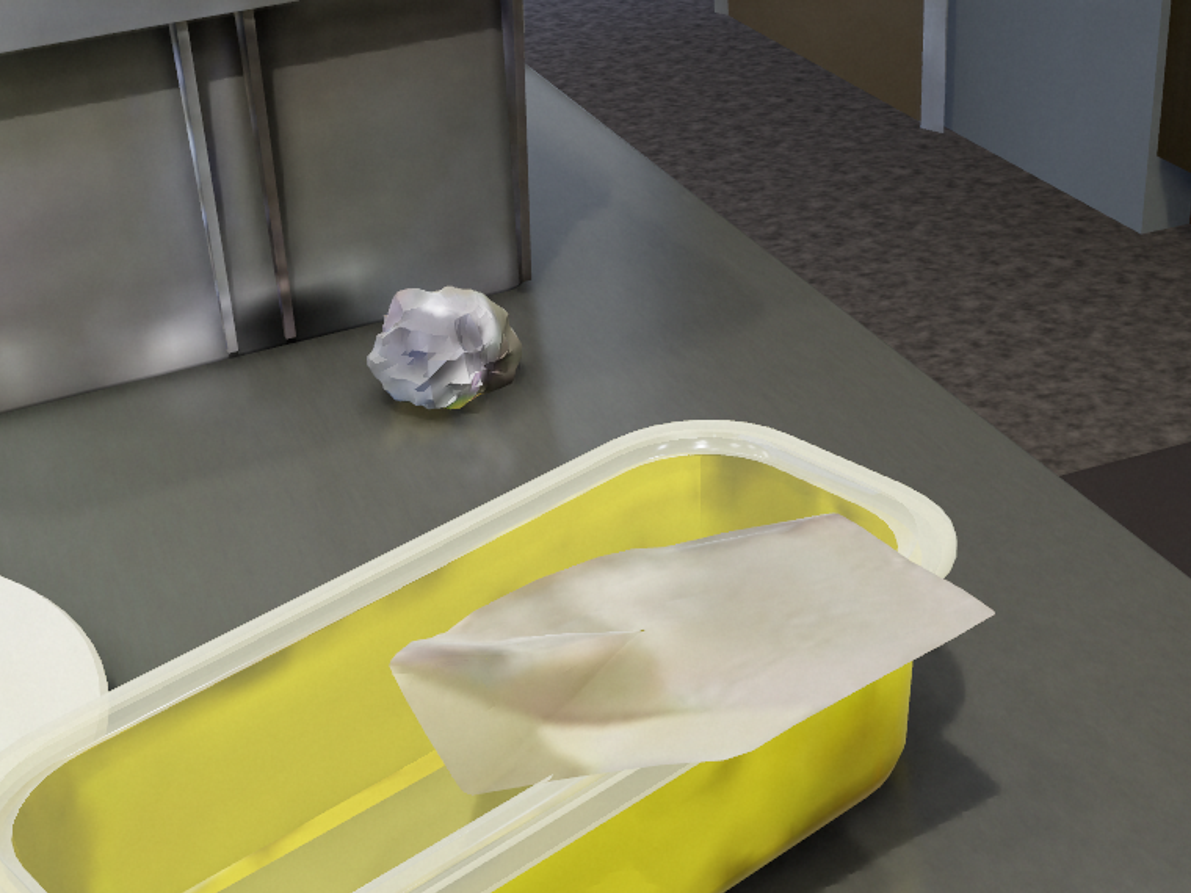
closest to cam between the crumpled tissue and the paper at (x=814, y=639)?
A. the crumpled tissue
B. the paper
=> B. the paper
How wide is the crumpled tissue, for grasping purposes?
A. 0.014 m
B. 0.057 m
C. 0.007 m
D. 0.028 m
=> B. 0.057 m
